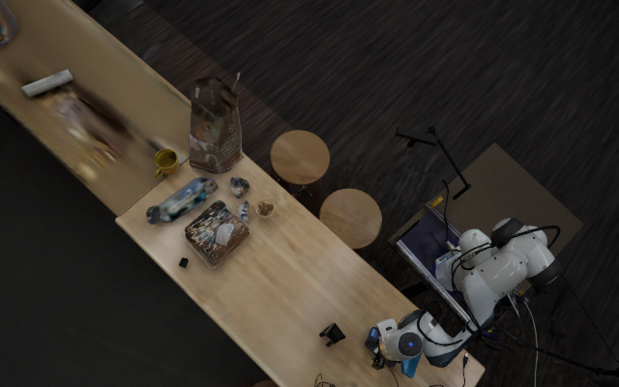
For this image, is the camera closer to the stool at (299, 161) or not, when compared with the elongated wrapped package at (203, 185)? True or false?
Answer: false
What's the distance from my viewpoint to the yellow mug at (171, 165)?
Answer: About 1.79 m from the camera.
Can you tell me which is farther away, the spot at (91, 310) or the paper bag at (215, 146)?
Answer: Looks like the spot at (91, 310).
Of the spot at (238, 272) and the spot at (178, 353), which has the smaller depth?
Answer: Closer: the spot at (238, 272)
How far is the packaged food at (222, 224) located from the stool at (299, 161)?
Answer: 0.75 m
Guess how far the packaged food at (222, 224) is from the lens.
Answer: About 1.64 m from the camera.
